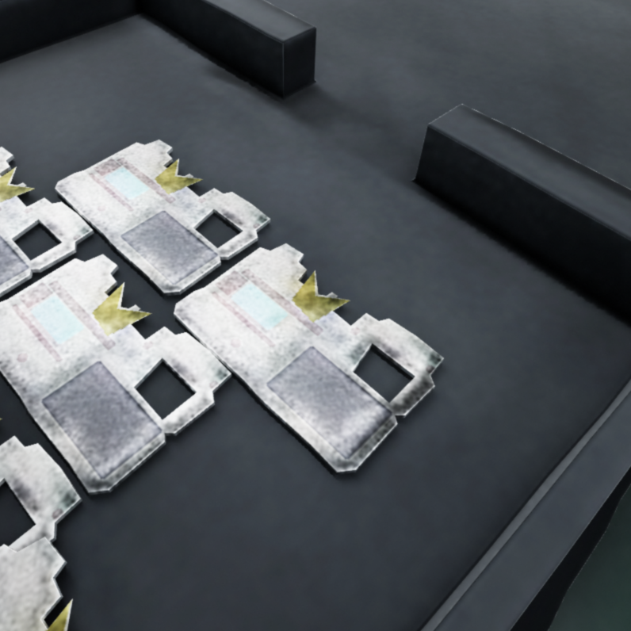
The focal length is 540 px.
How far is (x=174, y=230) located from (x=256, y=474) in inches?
3.28

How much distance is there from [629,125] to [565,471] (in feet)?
0.550

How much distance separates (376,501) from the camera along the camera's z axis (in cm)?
12.4

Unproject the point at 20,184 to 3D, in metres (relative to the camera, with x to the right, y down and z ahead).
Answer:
(-0.101, -0.045, 0.180)

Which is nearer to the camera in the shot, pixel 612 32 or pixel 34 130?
pixel 34 130

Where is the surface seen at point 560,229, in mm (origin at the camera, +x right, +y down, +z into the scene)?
(71, -25, 159)

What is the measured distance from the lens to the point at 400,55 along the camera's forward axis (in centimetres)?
24.2

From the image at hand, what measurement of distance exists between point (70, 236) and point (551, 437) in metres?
0.149

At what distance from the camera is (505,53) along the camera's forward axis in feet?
0.806

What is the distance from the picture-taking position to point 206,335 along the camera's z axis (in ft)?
0.480

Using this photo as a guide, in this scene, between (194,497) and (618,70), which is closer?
(194,497)

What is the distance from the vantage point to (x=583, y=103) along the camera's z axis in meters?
0.223

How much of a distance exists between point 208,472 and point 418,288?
8.0cm

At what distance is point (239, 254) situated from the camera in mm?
168

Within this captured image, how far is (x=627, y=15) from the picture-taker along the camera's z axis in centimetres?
27.0

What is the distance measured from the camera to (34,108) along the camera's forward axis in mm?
211

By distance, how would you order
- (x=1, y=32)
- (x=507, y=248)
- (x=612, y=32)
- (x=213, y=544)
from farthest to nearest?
1. (x=612, y=32)
2. (x=1, y=32)
3. (x=507, y=248)
4. (x=213, y=544)
